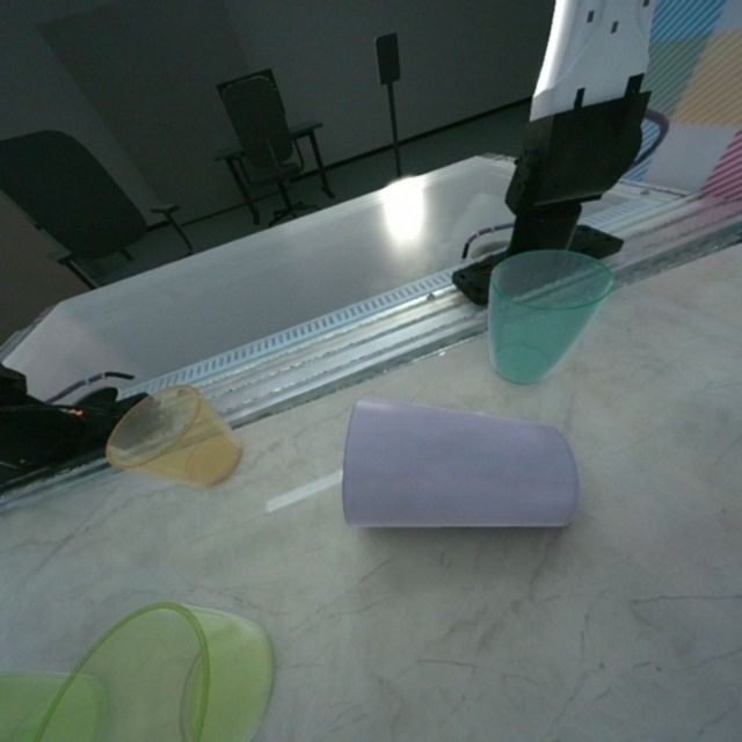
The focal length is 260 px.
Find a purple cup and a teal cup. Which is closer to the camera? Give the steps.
Purple cup: pixel (513, 484), depth ≈ 14.4 cm
Teal cup: pixel (551, 300), depth ≈ 23.8 cm
Depths: 14.4 < 23.8
Closer: purple cup
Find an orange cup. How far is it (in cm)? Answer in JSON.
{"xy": [184, 455], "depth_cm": 20.0}
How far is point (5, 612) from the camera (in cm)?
21.5
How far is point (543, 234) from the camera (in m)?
0.286
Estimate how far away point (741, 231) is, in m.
0.359
